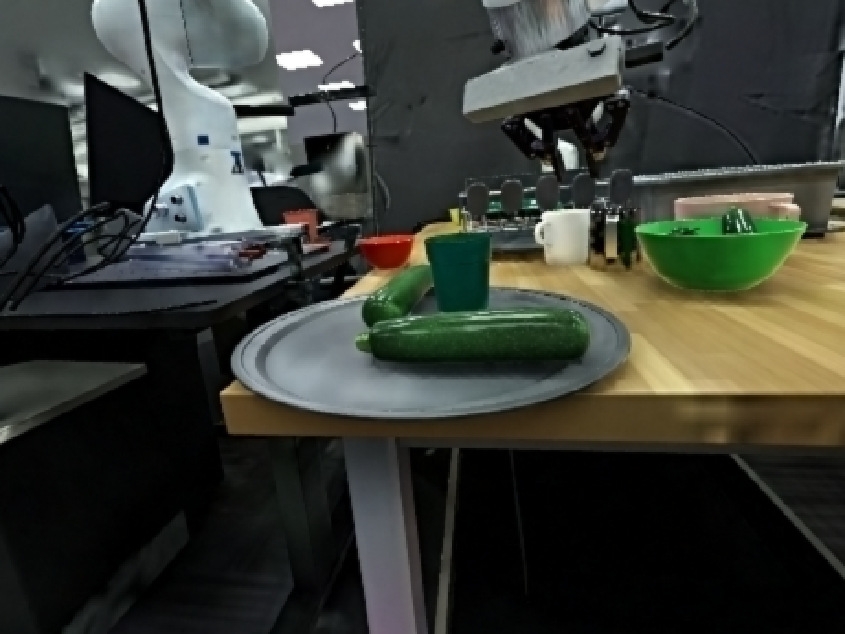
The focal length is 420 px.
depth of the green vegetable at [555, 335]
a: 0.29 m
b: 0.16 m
a

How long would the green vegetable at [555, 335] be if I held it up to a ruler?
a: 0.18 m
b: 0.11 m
a

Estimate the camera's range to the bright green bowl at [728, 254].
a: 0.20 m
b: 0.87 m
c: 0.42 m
c

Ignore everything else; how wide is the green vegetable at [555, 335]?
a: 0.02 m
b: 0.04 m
b

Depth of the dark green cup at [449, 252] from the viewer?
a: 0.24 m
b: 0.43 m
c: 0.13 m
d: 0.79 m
b

